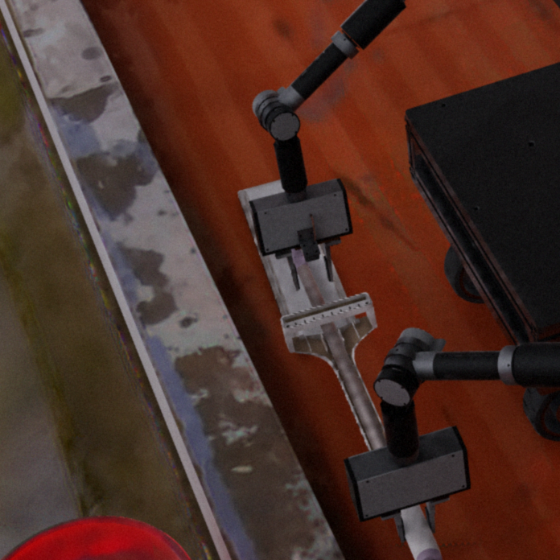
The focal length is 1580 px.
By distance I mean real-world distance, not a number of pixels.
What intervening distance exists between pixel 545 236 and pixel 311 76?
19.02 inches

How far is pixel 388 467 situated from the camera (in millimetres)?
2018

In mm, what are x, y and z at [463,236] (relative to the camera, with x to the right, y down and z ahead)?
(278, -65, 2390)

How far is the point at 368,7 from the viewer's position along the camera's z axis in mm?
2442

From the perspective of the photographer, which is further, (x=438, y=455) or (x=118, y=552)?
(x=118, y=552)

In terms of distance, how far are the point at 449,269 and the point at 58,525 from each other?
805mm

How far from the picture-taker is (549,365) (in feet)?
5.917

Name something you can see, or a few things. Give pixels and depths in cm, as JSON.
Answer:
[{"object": "long metal rod", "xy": [366, 420], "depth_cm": 233.5}]

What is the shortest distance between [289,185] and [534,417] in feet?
1.738

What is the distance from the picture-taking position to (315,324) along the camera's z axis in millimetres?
2481

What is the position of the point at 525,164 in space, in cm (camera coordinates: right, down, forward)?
(36.1, -17.0, 232.4)

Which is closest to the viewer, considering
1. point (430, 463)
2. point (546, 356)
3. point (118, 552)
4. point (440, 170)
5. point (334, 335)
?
point (546, 356)

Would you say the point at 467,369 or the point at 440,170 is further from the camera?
the point at 440,170

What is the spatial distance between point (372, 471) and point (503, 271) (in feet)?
1.172

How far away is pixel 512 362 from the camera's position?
1.870m

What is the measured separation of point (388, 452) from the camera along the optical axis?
2.036 m

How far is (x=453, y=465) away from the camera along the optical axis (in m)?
2.035

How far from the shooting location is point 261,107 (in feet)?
8.146
